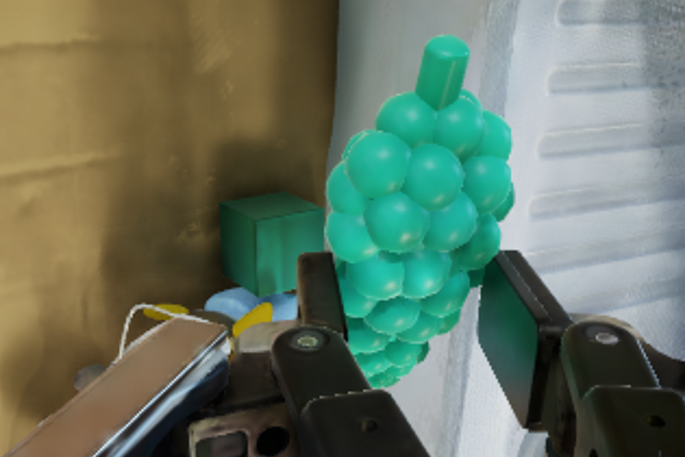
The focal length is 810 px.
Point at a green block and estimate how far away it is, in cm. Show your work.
Position in the image: (277, 233)
Endpoints: (222, 244), (323, 244)
Apparent size = 323 - 222 = 101 px
True size ~ 3.9 cm
Distance from the camera = focal length * true size / apparent size = 810 * 3.9 / 101 = 31.3 cm
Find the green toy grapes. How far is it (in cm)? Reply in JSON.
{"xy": [427, 140], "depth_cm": 14.8}
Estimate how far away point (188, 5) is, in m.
0.266
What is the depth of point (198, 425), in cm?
11.8
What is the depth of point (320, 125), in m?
0.312
